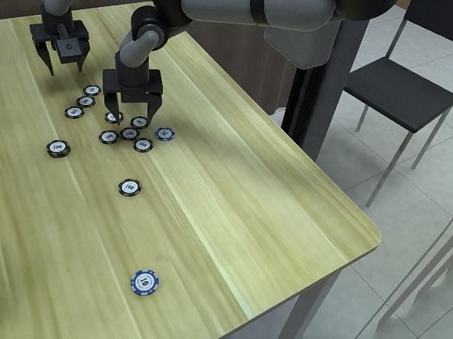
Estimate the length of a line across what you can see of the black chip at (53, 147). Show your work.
Actual span ≈ 4.0 cm
Endpoints: (46, 147), (68, 147)
Span in the image = 68 - 46 = 22 px
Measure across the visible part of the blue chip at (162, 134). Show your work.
Actual span ≈ 4.0 cm
Endpoints: (155, 134), (174, 134)
Span in the image = 174 - 155 = 19 px
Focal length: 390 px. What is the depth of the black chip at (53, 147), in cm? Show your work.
Distance from the camera = focal length · actual span / span in the image = 390 · 4.0 / 22 = 70.9 cm
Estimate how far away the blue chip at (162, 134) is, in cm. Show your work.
Distance from the camera = focal length · actual span / span in the image = 390 · 4.0 / 19 = 82.1 cm
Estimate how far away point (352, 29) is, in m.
0.963
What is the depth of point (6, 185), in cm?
67.4
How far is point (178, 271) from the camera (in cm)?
59.6
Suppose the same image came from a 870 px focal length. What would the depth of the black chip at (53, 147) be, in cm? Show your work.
Distance from the camera = focal length · actual span / span in the image = 870 · 4.0 / 22 = 158.2 cm
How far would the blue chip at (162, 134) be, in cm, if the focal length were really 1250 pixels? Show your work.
Distance from the camera = focal length · actual span / span in the image = 1250 · 4.0 / 19 = 263.2 cm
